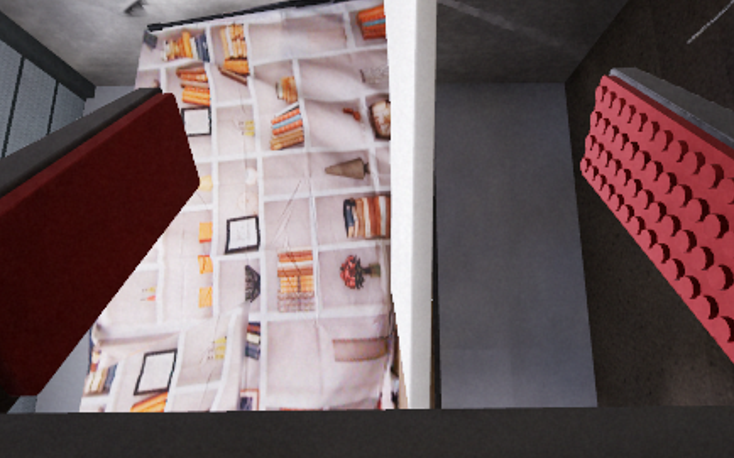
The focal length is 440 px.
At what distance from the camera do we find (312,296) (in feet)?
4.219

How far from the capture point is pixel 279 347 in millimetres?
1258

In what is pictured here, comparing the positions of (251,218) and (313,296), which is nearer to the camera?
(313,296)

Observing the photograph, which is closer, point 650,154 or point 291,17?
point 650,154

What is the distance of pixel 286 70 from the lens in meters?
1.512

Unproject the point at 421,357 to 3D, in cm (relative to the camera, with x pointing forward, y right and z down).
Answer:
(44.9, 5.6, 12.9)

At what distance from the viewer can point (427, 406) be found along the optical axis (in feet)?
1.482

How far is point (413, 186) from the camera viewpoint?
1.440 ft

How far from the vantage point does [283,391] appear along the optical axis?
1.228 m

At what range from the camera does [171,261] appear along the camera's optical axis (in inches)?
53.03

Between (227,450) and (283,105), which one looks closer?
(227,450)

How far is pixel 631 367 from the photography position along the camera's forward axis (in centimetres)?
161.3

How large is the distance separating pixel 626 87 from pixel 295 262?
1.273 meters

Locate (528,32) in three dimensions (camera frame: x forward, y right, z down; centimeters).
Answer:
(180.8, 67.6, -82.0)

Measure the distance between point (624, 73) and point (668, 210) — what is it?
31 millimetres

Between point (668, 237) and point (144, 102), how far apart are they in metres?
0.094

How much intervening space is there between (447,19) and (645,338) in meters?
1.398
